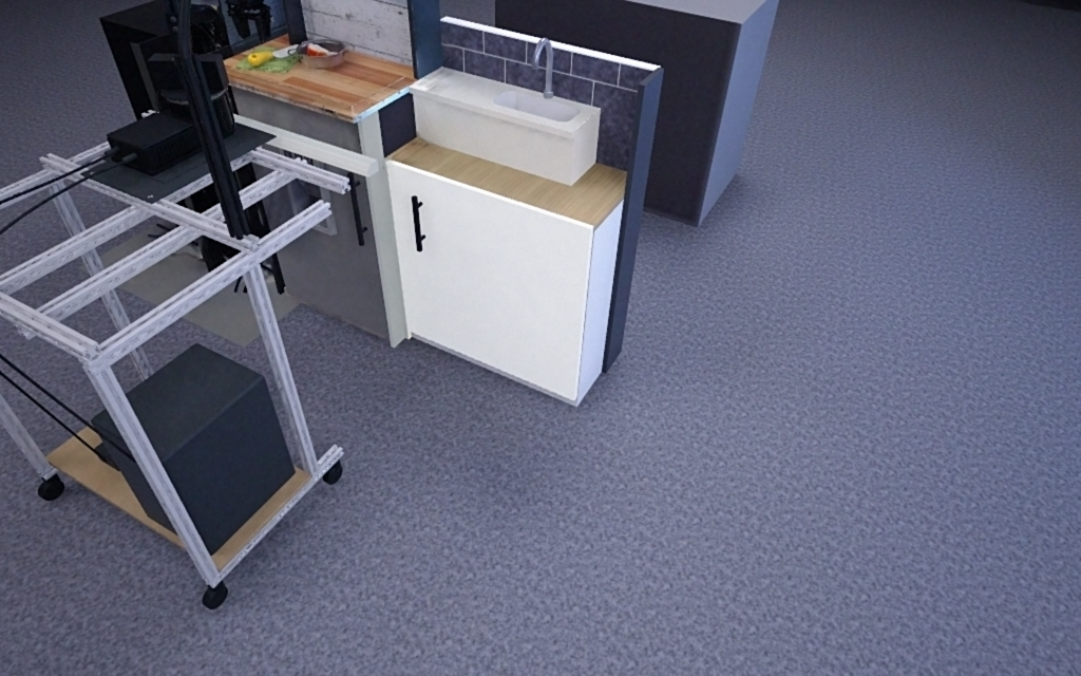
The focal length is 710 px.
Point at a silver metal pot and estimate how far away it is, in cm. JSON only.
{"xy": [307, 60], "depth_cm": 144.4}
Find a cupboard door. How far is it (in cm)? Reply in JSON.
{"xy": [517, 276], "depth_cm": 142.6}
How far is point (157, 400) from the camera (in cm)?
110.8
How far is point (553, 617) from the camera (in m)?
1.23
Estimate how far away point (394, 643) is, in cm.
118.9
